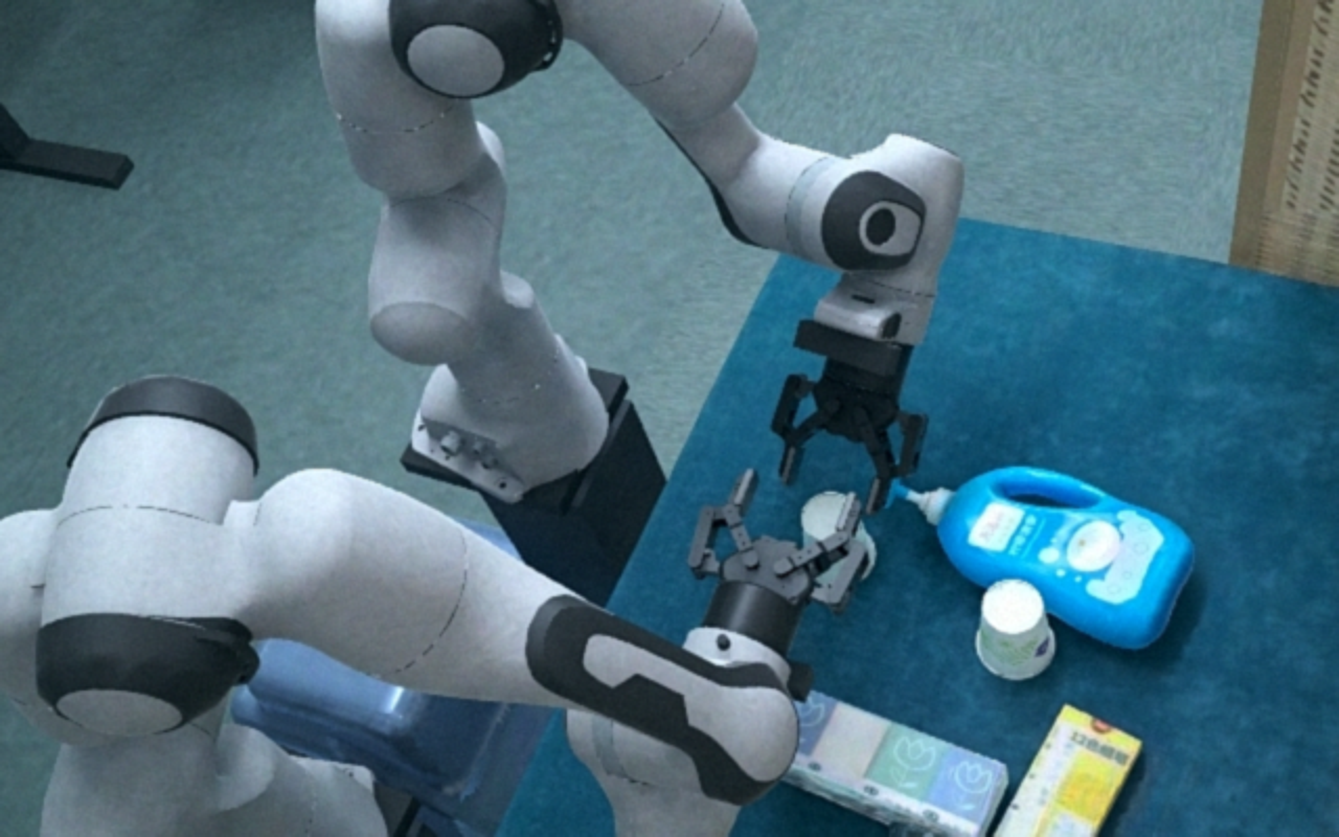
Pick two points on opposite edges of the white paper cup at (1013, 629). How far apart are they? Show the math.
True size: about 6.3 cm
Endpoints: (979, 629), (1049, 629)
Size in pixels = 1049 - 979 = 70 px
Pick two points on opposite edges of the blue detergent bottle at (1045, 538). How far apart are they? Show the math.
True size: about 22.1 cm
Endpoints: (954, 497), (1175, 598)
Size in pixels = sqrt((1175 - 954)^2 + (598 - 497)^2) = 243 px
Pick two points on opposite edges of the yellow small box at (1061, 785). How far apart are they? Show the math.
True size: about 7.4 cm
Endpoints: (1029, 768), (1108, 810)
Size in pixels = sqrt((1108 - 1029)^2 + (810 - 768)^2) = 89 px
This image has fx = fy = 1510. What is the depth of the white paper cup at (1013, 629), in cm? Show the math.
Distance = focal length * true size / size in pixels = 1510 * 6.3 / 70 = 135.9 cm
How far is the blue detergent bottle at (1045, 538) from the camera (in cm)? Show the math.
Distance = focal length * true size / size in pixels = 1510 * 22.1 / 243 = 137.3 cm
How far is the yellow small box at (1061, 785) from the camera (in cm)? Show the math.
Distance = focal length * true size / size in pixels = 1510 * 7.4 / 89 = 125.6 cm
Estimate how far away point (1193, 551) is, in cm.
138.1
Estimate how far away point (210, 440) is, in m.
0.898
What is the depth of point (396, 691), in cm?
150.3
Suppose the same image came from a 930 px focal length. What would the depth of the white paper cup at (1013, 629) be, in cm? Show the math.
Distance = focal length * true size / size in pixels = 930 * 6.3 / 70 = 83.7 cm
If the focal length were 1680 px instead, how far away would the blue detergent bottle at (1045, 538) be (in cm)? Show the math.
Distance = focal length * true size / size in pixels = 1680 * 22.1 / 243 = 152.8 cm
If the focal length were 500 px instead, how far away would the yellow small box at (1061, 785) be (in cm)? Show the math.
Distance = focal length * true size / size in pixels = 500 * 7.4 / 89 = 41.6 cm
